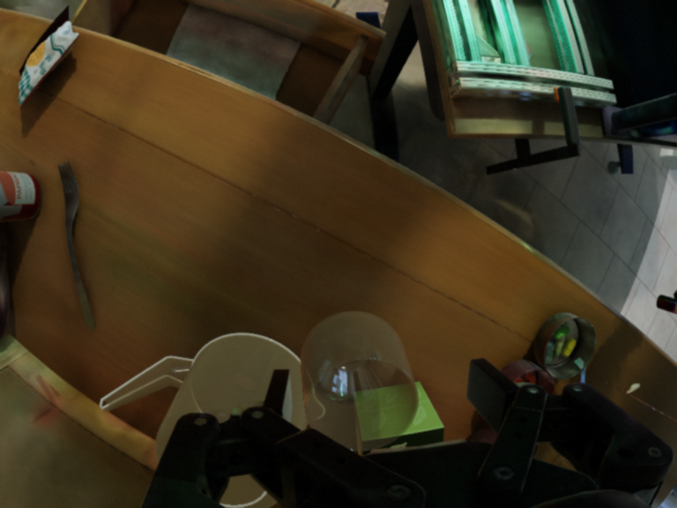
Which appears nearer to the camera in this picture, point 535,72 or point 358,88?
point 535,72

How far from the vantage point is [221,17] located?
0.487m

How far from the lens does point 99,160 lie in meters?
0.281

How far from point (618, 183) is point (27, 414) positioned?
6.436ft

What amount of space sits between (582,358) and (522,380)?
7.7 centimetres

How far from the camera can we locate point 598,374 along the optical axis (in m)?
0.341

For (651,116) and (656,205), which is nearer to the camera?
(651,116)

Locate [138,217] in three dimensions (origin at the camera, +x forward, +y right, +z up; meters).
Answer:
(0.291, -0.191, 0.035)

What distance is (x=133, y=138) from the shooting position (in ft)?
0.922

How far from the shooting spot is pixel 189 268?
0.300 metres

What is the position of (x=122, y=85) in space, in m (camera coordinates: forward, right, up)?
(0.273, -0.220, 0.171)

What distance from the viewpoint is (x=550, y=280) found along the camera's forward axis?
0.319 meters

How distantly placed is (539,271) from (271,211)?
27.5cm

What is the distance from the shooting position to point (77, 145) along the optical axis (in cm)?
27.7

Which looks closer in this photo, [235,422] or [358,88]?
[235,422]

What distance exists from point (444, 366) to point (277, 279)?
0.187 meters

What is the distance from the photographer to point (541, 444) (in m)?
0.349
